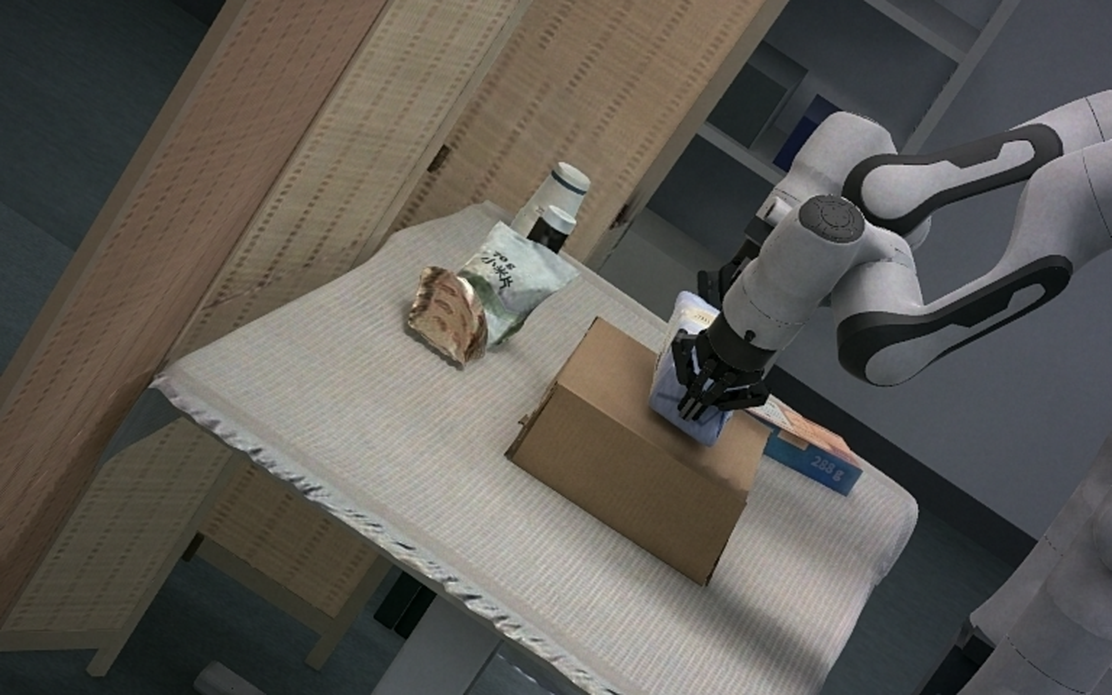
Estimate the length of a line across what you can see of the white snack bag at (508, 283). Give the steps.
Actual size ≈ 9.9 cm
Edges: (477, 250), (533, 309)
Size in the image = √((533 − 477)² + (309 − 250)²) = 81 px
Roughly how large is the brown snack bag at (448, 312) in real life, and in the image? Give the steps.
Actual size ≈ 10.0 cm
Edges: (417, 293), (487, 337)
Size in the image = √((487 − 417)² + (337 − 293)²) = 83 px
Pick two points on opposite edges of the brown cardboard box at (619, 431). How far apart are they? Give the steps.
Actual size ≈ 25.6 cm
Edges: (548, 384), (742, 512)
Size in the image = √((742 − 548)² + (512 − 384)²) = 232 px
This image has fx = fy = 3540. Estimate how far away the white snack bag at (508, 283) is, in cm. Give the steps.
Distance from the camera = focal length × actual size / size in the image = 3540 × 9.9 / 81 = 432.7 cm
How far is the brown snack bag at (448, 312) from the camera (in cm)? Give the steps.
Distance from the camera = focal length × actual size / size in the image = 3540 × 10.0 / 83 = 426.5 cm
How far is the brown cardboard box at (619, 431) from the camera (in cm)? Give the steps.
Distance from the camera = focal length × actual size / size in the image = 3540 × 25.6 / 232 = 390.6 cm
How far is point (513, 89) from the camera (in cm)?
490.2
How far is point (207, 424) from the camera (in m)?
3.498
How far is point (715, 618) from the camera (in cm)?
385.6
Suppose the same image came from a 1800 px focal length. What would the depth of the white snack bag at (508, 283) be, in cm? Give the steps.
Distance from the camera = focal length × actual size / size in the image = 1800 × 9.9 / 81 = 220.0 cm
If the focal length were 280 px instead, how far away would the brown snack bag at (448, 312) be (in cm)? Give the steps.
Distance from the camera = focal length × actual size / size in the image = 280 × 10.0 / 83 = 33.7 cm
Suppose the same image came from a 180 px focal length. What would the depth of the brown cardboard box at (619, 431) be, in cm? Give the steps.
Distance from the camera = focal length × actual size / size in the image = 180 × 25.6 / 232 = 19.9 cm
